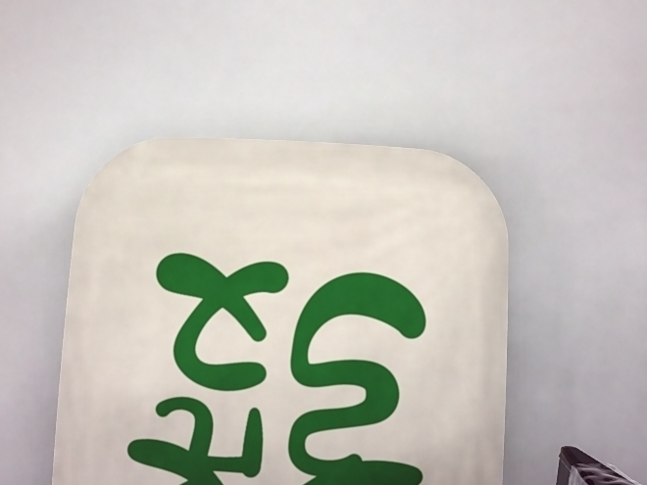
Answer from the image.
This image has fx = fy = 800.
1. Q: distance between the point at (410, 66) and the point at (170, 53)? Report lengths in cm.
6cm.
2. Pick the farther one: the point at (158, 211) or the point at (410, 66).
The point at (410, 66).
3. Depth reading at the point at (121, 67)? Report lengths in cm.
21cm.
4. How far apart, point to point, are the point at (340, 177) and the point at (290, 352)? Report lengths in cm.
3cm.
5. Is the camera closer to the point at (170, 53) than to the point at (340, 177)? Write 1 for yes and 0 for no.
0
6. Does the point at (388, 246) fall at a range of less than 20cm from the camera? Write 1 for yes and 0 for no.
1
7. Tell me the distance between the camera and the point at (290, 352). Report lengths in cm.
14cm.
